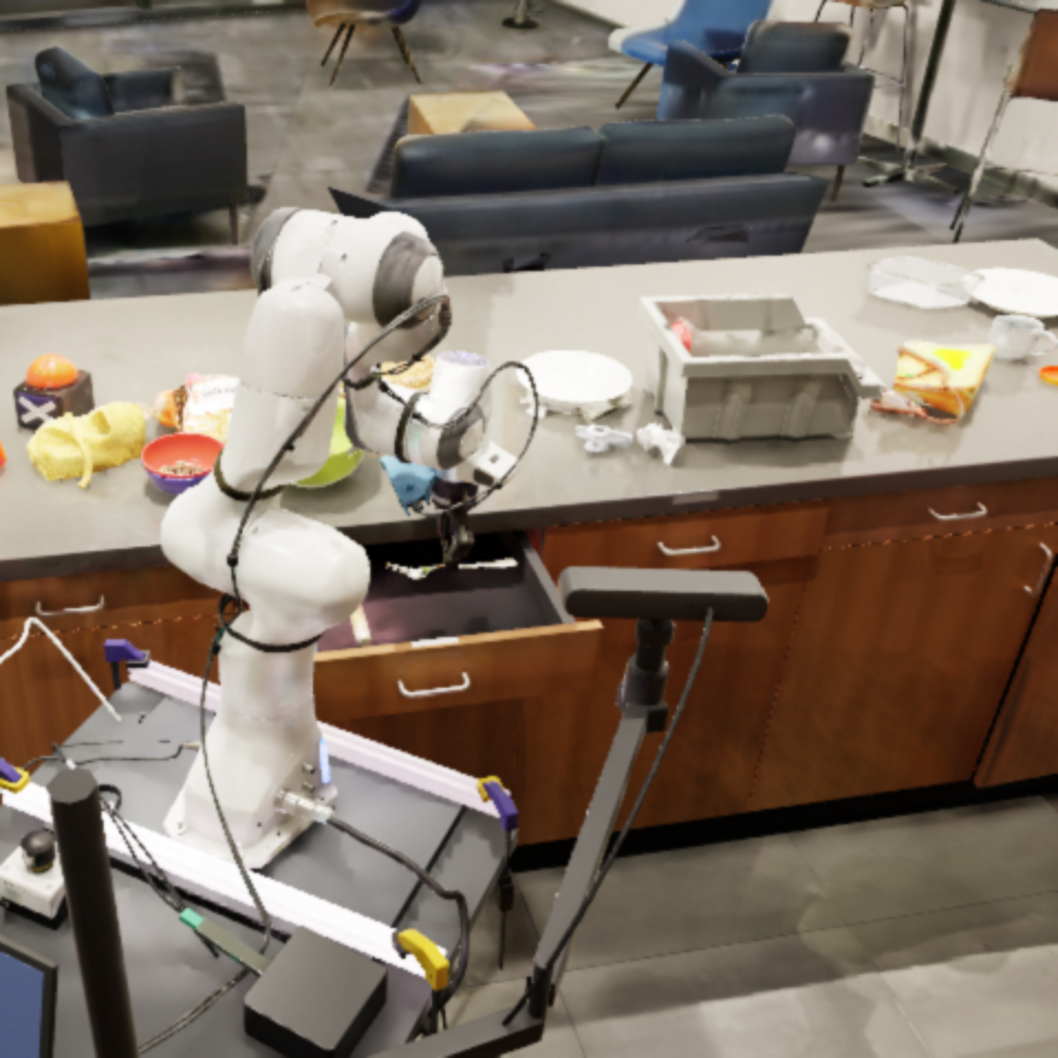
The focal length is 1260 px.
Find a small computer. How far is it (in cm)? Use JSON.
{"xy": [329, 1021], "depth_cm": 127.3}
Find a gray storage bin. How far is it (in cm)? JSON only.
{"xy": [787, 380], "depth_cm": 214.7}
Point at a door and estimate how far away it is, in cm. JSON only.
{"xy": [913, 638], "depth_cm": 240.0}
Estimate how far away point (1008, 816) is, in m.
2.72
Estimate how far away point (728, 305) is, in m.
2.32
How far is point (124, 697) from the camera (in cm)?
175.4
